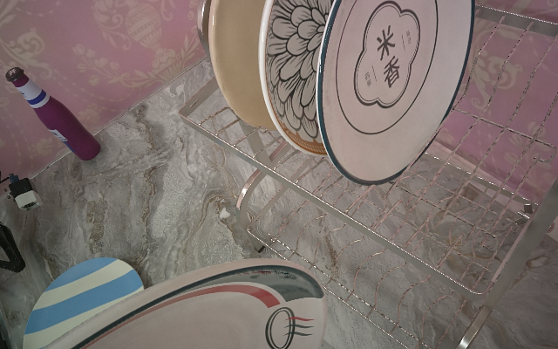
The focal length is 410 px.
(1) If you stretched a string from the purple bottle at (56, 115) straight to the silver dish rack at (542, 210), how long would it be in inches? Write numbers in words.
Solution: thirty inches
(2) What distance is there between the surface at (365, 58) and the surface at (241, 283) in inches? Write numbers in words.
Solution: eight inches
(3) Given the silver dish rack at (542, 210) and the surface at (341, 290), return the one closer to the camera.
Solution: the silver dish rack at (542, 210)
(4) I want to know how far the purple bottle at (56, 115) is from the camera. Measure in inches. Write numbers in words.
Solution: thirty inches
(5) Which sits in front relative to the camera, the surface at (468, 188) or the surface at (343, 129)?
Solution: the surface at (343, 129)
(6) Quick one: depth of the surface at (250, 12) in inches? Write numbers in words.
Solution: fourteen inches
